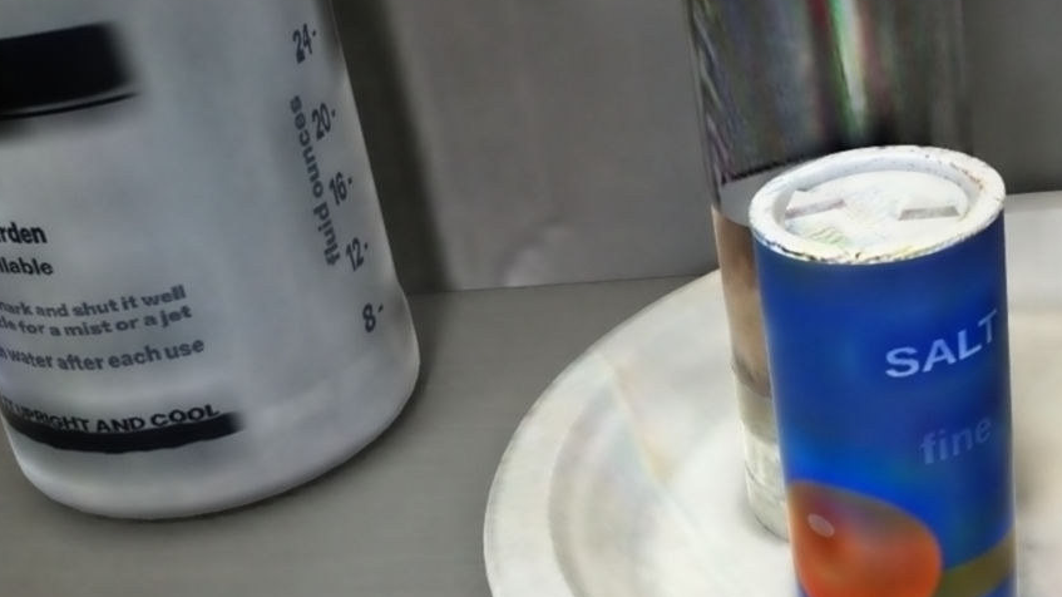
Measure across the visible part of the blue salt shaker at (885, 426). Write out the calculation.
Real size ≈ 3.9 cm
Edge pixels: (776, 430), (1011, 422)
Size in pixels = sqrt((1011 - 776)^2 + (430 - 422)^2) = 235 px
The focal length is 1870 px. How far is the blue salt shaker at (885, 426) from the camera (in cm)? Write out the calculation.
Distance = focal length * real size / size in pixels = 1870 * 3.9 / 235 = 31.0 cm
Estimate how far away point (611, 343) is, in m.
0.427
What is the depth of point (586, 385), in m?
0.412
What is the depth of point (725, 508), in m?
0.393
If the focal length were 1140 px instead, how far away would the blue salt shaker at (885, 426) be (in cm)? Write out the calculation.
Distance = focal length * real size / size in pixels = 1140 * 3.9 / 235 = 18.9 cm
